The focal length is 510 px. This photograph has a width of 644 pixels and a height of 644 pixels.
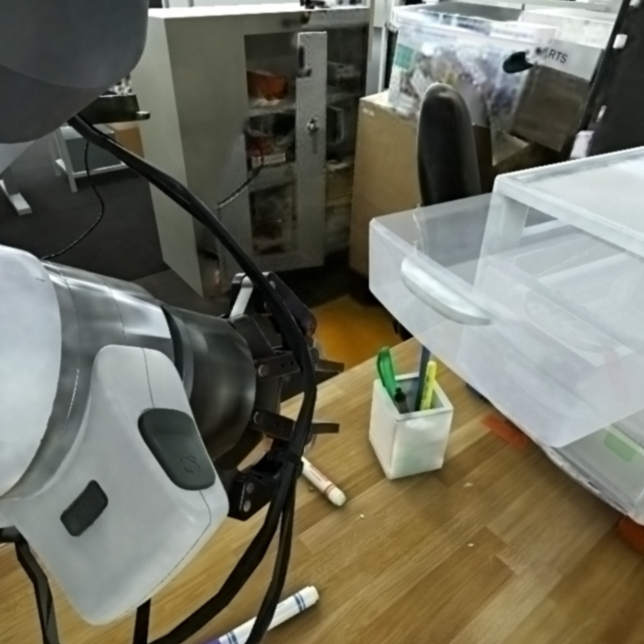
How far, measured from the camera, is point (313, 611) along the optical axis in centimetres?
46.8

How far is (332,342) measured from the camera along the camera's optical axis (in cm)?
206.5

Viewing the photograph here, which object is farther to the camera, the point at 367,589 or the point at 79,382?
the point at 367,589

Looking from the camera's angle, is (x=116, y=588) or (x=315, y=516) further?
(x=315, y=516)

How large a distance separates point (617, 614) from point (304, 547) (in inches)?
11.48

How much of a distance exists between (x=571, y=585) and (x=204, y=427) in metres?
0.444

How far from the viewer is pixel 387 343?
2.059 meters

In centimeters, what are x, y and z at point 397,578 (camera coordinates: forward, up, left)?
(49.4, -24.6, -7.3)

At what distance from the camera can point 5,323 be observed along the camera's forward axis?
0.150 metres

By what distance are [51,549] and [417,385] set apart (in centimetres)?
47.0

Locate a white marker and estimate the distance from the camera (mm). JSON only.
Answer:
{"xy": [292, 608], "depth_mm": 457}

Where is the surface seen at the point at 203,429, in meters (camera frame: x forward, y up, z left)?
(0.222, -0.047, 0.051)

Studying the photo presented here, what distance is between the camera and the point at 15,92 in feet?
0.402

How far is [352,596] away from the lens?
0.480 m

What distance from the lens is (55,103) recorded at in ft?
0.440

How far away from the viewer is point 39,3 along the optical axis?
11.1 cm

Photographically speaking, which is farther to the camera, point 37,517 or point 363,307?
point 363,307

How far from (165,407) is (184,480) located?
2.9 cm
